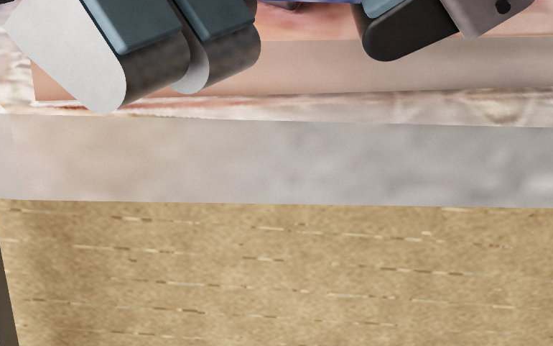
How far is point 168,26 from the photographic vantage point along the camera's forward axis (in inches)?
7.16

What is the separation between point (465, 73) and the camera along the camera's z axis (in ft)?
1.053

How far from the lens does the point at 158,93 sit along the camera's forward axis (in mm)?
305

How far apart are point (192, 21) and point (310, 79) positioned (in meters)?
0.121

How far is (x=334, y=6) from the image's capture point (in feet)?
1.049

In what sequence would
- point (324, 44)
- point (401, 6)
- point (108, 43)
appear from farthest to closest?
1. point (324, 44)
2. point (401, 6)
3. point (108, 43)

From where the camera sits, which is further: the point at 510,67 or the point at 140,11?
the point at 510,67

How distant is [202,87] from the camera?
0.648 ft

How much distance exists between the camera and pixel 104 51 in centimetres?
16.9

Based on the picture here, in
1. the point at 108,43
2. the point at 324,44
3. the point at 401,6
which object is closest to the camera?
the point at 108,43

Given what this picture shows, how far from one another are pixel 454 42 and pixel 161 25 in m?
0.159

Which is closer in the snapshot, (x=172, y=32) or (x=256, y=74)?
(x=172, y=32)

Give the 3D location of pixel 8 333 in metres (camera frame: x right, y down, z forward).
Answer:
(-0.295, 0.177, 0.942)

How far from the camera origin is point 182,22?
0.638ft

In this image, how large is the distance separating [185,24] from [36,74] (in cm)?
11.6

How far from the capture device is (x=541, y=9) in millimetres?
330

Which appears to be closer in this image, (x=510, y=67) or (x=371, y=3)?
(x=371, y=3)

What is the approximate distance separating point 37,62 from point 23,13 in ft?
0.034

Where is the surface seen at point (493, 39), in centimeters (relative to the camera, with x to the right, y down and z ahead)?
(8.0, -4.9, 31.2)

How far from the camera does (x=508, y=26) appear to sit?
31.8 centimetres

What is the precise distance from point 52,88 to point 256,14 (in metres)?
0.077

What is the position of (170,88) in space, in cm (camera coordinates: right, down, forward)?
(-3.8, -3.0, 30.5)
